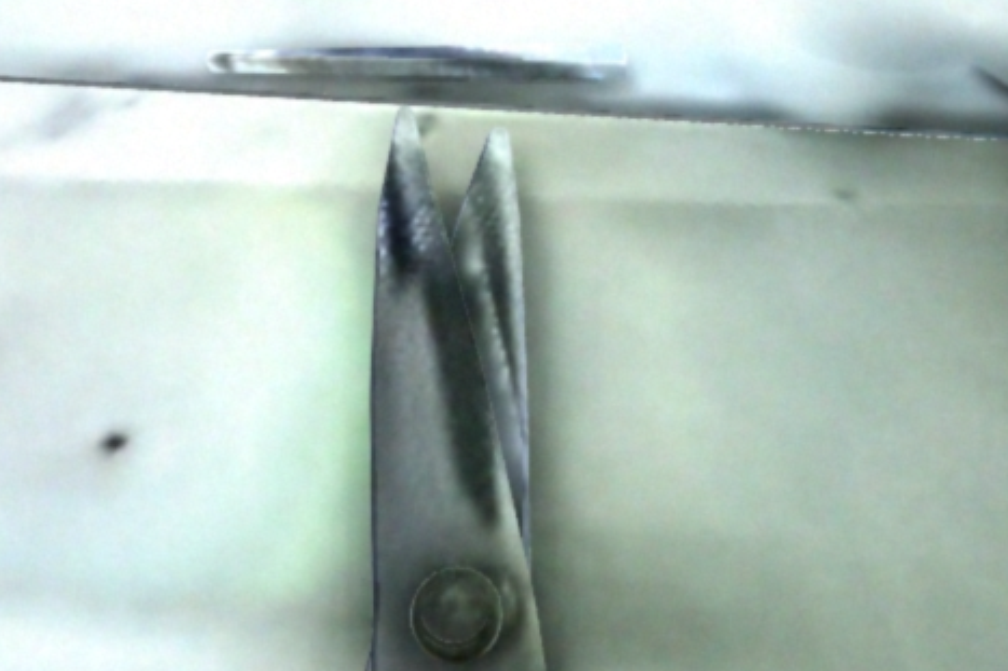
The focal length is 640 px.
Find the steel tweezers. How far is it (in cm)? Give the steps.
Pixel: (232, 61)
Endpoints: (207, 61), (625, 61)
Size in the image = 625 - 207 = 418 px
Actual size ≈ 11.7 cm
Depth = focal length × actual size / size in the image = 640 × 11.7 / 418 = 17.9 cm
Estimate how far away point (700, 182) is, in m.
0.156
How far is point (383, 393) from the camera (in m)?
0.106
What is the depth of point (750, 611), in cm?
9.9
